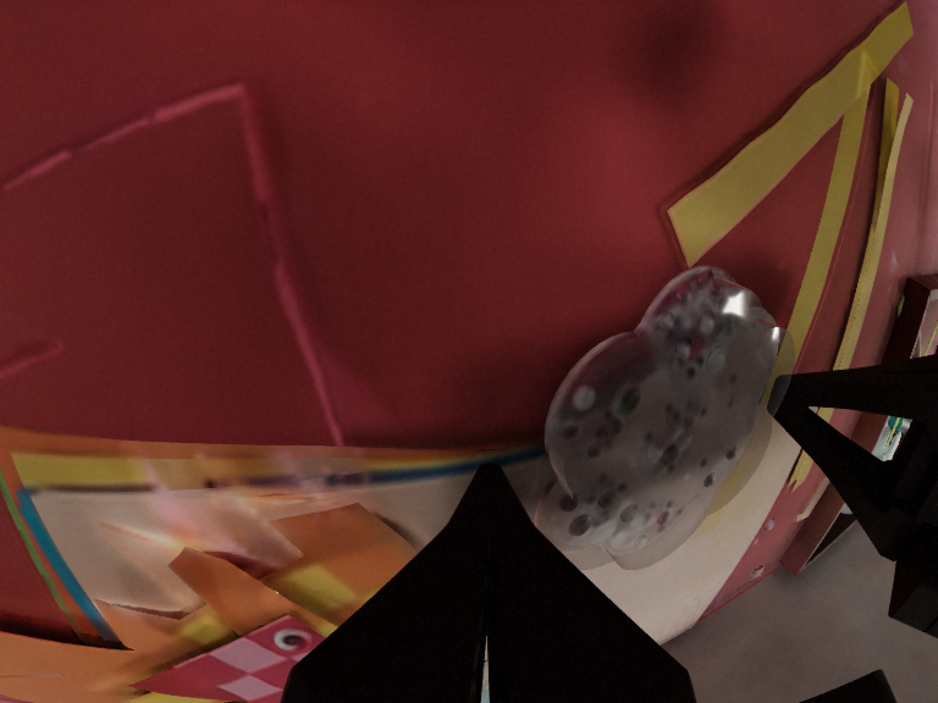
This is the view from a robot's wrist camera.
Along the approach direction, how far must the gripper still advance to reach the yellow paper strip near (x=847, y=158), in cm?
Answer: 6.0 centimeters
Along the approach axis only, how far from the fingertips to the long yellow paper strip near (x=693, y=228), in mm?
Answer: 23 millimeters
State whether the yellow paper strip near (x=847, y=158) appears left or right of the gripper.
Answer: Right
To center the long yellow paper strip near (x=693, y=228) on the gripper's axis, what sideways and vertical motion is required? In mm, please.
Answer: 50 millimeters right, then 60 millimeters up
